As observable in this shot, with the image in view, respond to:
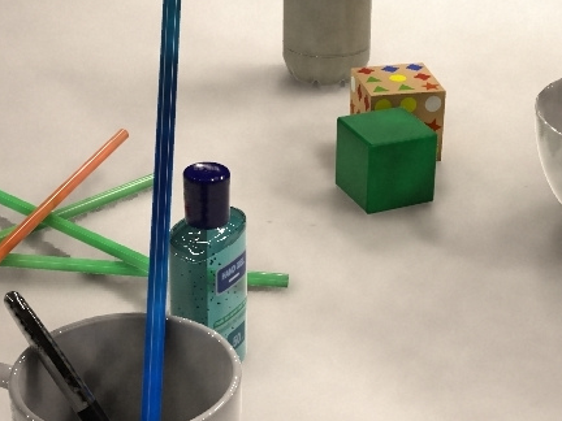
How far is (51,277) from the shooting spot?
0.80 m

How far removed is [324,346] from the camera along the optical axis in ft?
2.43

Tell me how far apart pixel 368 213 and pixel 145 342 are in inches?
12.91

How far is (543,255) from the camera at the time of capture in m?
0.83

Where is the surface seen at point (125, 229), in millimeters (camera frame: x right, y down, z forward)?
(-97, 12, 857)

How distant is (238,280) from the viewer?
27.29 inches

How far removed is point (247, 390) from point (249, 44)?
1.660ft

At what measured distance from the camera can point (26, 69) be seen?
109.5cm

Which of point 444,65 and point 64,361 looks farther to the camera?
point 444,65

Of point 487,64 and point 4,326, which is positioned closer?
point 4,326

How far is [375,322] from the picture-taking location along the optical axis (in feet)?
2.50

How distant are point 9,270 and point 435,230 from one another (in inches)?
10.30

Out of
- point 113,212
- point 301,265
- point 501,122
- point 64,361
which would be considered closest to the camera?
point 64,361

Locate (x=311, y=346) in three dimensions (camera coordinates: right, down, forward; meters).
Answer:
(0.017, 0.074, 0.739)

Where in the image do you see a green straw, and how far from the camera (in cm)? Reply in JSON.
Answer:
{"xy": [81, 268], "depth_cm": 79.5}

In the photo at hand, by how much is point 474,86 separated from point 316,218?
0.864 ft

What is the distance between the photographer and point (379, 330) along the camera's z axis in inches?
29.67

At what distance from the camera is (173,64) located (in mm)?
600

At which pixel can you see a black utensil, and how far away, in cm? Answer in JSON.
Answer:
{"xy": [21, 318], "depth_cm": 55.1}

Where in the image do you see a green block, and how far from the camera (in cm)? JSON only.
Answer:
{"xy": [393, 156], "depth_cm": 86.4}
